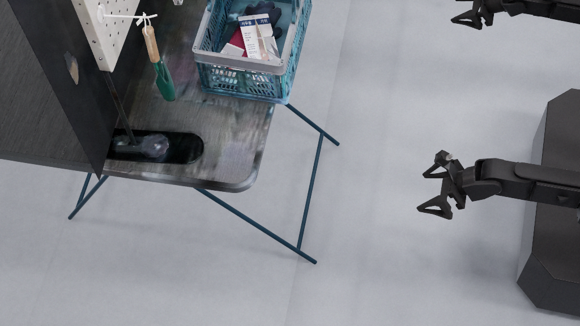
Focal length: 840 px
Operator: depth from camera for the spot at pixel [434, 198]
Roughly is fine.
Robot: 1.9 m.
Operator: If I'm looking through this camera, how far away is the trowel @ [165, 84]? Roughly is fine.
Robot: 1.6 m.
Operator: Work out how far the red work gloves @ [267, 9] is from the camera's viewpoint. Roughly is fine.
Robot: 2.0 m.
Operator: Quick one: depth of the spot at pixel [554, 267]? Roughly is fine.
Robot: 2.1 m.
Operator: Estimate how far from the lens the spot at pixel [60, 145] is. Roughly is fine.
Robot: 1.8 m.
